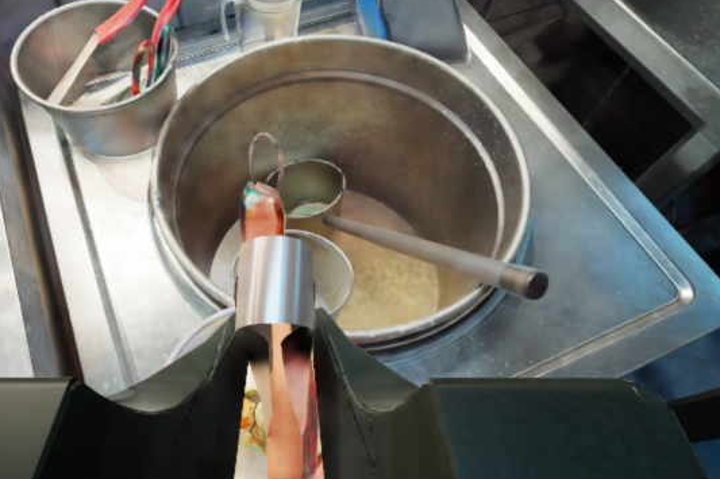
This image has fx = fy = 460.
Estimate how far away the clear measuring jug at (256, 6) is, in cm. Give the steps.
True size: about 10.0 cm
Edge pixels: (218, 6), (301, 6)
Size in the image = 301 - 218 = 83 px
Depth = focal length * true size / size in the image = 460 * 10.0 / 83 = 55.4 cm
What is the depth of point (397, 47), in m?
0.597
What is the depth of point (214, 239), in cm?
78.0
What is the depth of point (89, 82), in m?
0.609
